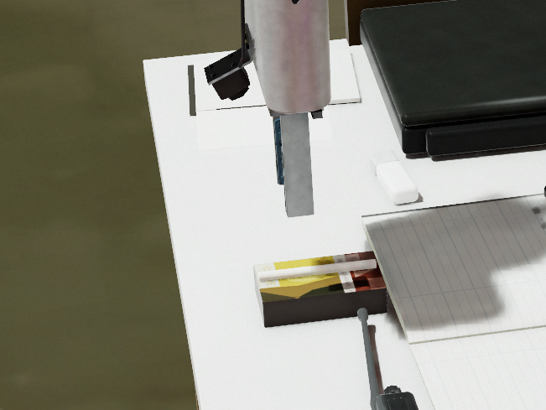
Can you tell me whether the small white block seen at (392,167) or pixel (236,59) is closer to the camera?
(A) the small white block seen at (392,167)
(B) pixel (236,59)
B
Can you tell me whether pixel (501,339) or pixel (517,93) is closer to the camera?
(A) pixel (517,93)
(B) pixel (501,339)
B
Can you tell if the white cigarette seen at (354,266) is more than 88 cm away from the camera?
(A) No
(B) Yes
B
From the camera, how far is pixel (360,205)?
(A) 334 cm
(B) 178 cm
(C) 627 cm
B
Pick the nearer of pixel (377,320) and pixel (232,138).
(A) pixel (377,320)
(B) pixel (232,138)
A
Give the depth of pixel (455,243) relative to the camera.
(A) 103 cm
(B) 168 cm
(C) 276 cm
(D) 452 cm
B
